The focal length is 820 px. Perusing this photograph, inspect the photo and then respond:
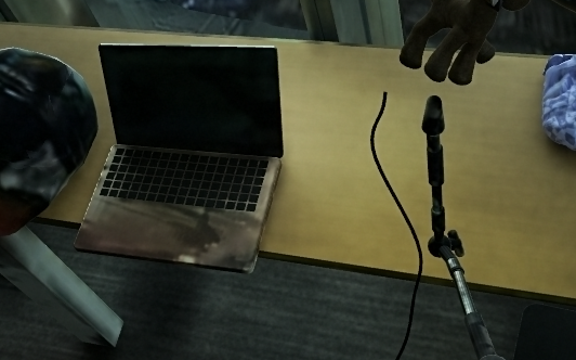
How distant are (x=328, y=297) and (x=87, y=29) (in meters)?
0.907

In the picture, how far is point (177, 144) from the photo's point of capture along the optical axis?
1515mm

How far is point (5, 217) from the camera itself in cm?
145.2

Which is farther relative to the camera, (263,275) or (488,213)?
(263,275)

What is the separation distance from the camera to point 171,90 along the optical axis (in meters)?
1.453

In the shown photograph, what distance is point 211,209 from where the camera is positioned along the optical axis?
56.16 inches

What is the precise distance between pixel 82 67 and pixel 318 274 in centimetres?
84.7

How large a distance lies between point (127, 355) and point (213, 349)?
0.777ft

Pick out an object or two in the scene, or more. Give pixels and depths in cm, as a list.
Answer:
- laptop (199, 148): 150.3 cm
- brown plush animal (470, 8): 117.3 cm

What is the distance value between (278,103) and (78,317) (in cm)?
90.0

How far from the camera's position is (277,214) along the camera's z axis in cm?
141.0

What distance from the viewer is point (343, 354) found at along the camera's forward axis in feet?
6.704

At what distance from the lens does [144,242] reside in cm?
142.0

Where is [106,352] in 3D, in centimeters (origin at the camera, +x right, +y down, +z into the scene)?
(-48.1, 45.8, 217.5)

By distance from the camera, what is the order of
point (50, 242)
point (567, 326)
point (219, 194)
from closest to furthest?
point (567, 326)
point (219, 194)
point (50, 242)

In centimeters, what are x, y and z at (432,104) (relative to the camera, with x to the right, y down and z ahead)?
(16.9, -8.8, 96.9)

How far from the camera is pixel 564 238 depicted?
1284 millimetres

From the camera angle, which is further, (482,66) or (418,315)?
(418,315)
